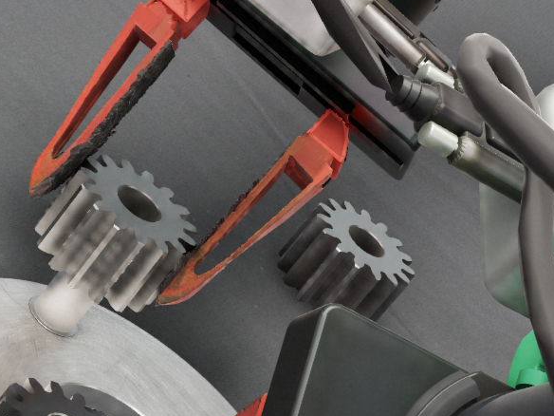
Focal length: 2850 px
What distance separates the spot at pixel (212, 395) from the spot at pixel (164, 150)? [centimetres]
14.7 centimeters
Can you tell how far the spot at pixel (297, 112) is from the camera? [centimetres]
110.7 centimeters
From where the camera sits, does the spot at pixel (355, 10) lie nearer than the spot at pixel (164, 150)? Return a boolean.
true
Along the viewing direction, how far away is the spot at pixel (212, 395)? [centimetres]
89.2 centimeters
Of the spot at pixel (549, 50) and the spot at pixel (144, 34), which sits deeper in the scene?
the spot at pixel (549, 50)
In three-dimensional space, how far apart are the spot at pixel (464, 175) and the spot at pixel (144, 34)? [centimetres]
33.6 centimeters
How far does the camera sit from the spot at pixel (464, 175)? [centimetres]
116.0 centimeters
